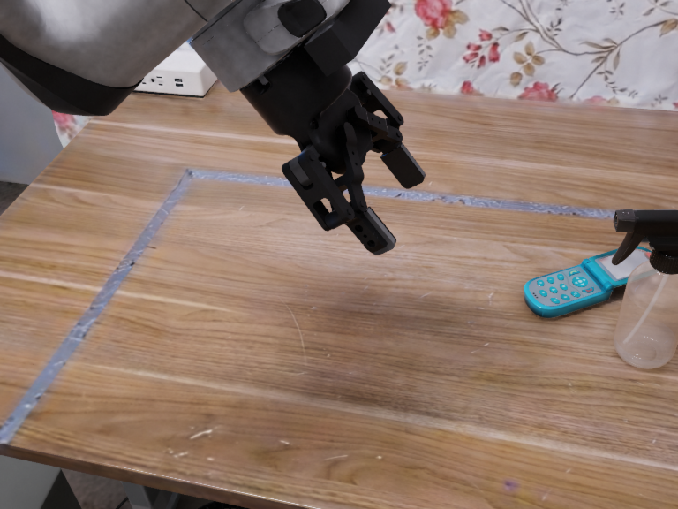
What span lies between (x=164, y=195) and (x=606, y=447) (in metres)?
0.646

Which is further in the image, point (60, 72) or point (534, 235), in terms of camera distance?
point (534, 235)

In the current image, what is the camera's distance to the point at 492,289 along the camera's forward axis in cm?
87.8

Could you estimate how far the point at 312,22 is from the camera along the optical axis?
20.14 inches

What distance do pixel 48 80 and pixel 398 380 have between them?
476 mm

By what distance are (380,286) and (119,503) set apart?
1.073m

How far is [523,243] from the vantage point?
93.4 cm

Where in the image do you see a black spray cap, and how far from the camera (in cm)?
(664, 235), 68.3 cm

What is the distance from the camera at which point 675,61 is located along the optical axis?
110.3 centimetres

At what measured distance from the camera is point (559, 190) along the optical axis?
3.310 ft

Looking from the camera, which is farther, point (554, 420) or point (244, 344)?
point (244, 344)

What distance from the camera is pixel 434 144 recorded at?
1107 mm

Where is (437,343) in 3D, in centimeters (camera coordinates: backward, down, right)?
(-82.2, 9.4, 10.5)

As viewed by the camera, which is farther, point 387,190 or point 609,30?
point 609,30

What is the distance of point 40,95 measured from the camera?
1.472 ft

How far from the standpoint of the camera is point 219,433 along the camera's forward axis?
29.59 inches

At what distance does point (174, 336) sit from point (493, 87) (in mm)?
653

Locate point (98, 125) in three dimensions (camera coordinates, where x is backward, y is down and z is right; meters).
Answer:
(-1.204, -0.202, -0.375)
